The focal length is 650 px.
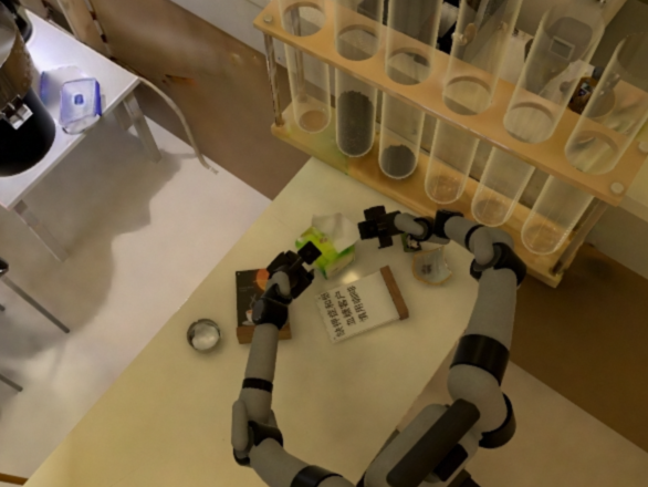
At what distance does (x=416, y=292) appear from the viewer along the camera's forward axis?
161.7 cm

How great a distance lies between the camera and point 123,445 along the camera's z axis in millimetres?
1461

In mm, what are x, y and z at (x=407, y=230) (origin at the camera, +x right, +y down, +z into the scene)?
(193, -28, 1536)

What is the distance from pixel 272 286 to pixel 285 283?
0.03 m

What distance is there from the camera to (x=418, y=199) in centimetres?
170.0

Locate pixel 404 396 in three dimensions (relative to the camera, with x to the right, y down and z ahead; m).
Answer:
(0.185, 0.356, 1.499)

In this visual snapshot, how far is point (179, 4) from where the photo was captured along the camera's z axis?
209.1 cm

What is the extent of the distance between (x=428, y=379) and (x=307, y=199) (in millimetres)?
568

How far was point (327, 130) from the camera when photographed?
5.933ft

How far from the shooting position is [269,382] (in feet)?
4.28

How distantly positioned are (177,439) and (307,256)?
1.712 ft

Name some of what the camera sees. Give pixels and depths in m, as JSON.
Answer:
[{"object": "wooden rack", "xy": [438, 79], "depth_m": 1.401}]

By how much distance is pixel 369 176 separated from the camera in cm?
173.6

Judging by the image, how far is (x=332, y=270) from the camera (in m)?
1.61

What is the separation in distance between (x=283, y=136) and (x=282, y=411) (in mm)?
758
